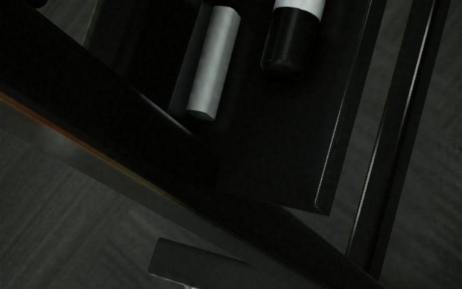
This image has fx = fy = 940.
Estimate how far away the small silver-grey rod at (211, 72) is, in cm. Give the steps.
Real size ≈ 4.4 cm
Endpoints: (199, 119), (229, 7)
Size in pixels = sqrt((229 - 199)^2 + (119 - 7)^2) = 116 px
Distance = focal length * real size / size in pixels = 940 * 4.4 / 116 = 35.7 cm
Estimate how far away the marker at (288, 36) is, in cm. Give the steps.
Real size ≈ 1.7 cm
Endpoints: (268, 31), (313, 42)
Size in pixels = sqrt((313 - 268)^2 + (42 - 31)^2) = 46 px
Distance = focal length * real size / size in pixels = 940 * 1.7 / 46 = 34.7 cm
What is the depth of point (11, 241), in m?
1.055
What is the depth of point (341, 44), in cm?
35.3
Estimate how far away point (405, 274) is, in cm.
88.7
